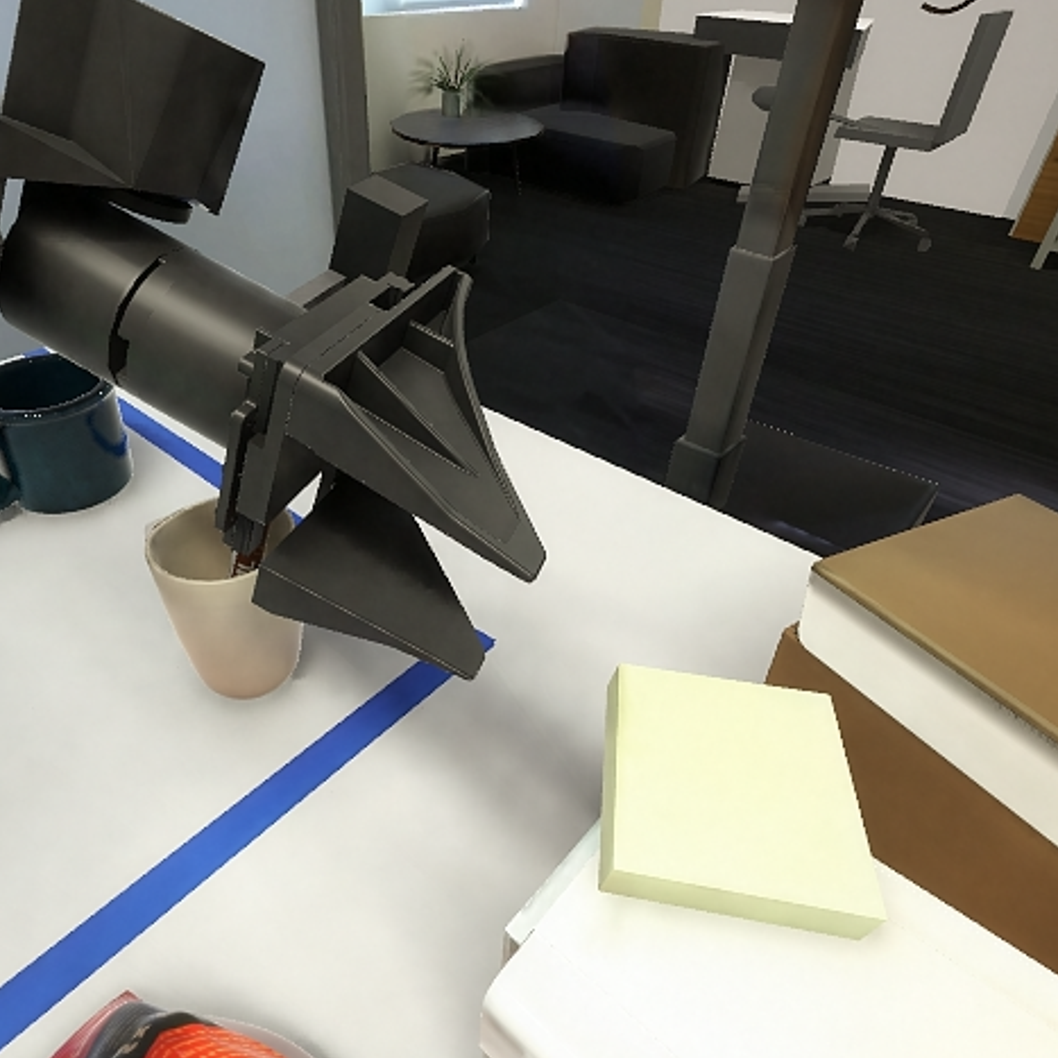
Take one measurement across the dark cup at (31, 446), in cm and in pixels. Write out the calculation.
Real size ≈ 12.3 cm
Endpoints: (14, 360), (45, 513)
Size in the image = sqrt((45 - 14)^2 + (513 - 360)^2) = 156 px
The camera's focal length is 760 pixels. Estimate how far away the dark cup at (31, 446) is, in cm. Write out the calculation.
Depth = focal length * real size / size in the image = 760 * 12.3 / 156 = 59.9 cm
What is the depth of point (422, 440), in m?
0.221
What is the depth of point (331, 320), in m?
0.240
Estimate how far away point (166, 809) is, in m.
0.391
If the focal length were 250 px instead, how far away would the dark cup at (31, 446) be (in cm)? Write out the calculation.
Depth = focal length * real size / size in the image = 250 * 12.3 / 156 = 19.7 cm
